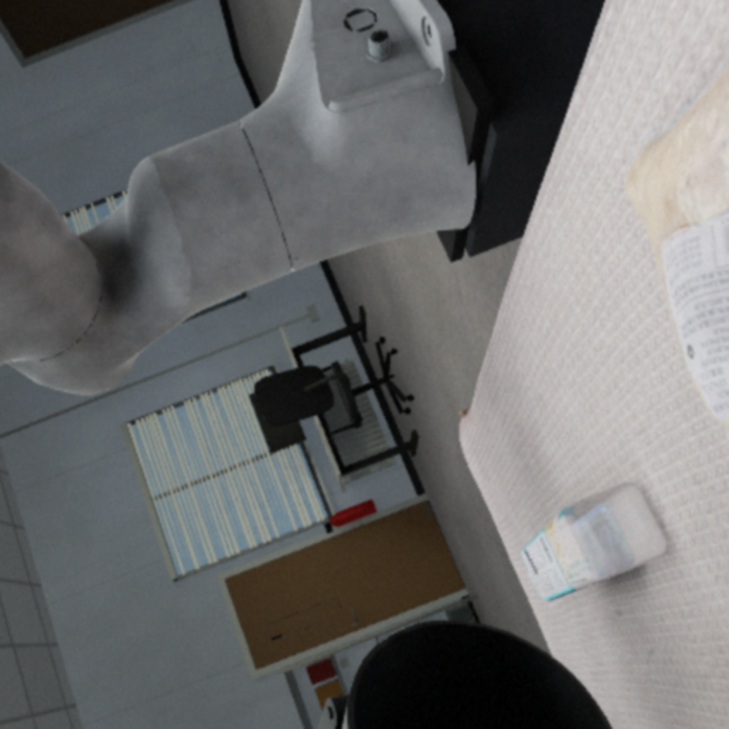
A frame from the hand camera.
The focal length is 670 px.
Taking 80 cm as the threshold, is point (444, 134) beyond it from the camera? Reply YES or NO. NO.
Report the depth value at the clear plastic bottle @ (594, 542). I need it in centimetres. Just the number. 39.4
Depth to point (659, 45), please. I need it in centimetres. Just the number. 29.3
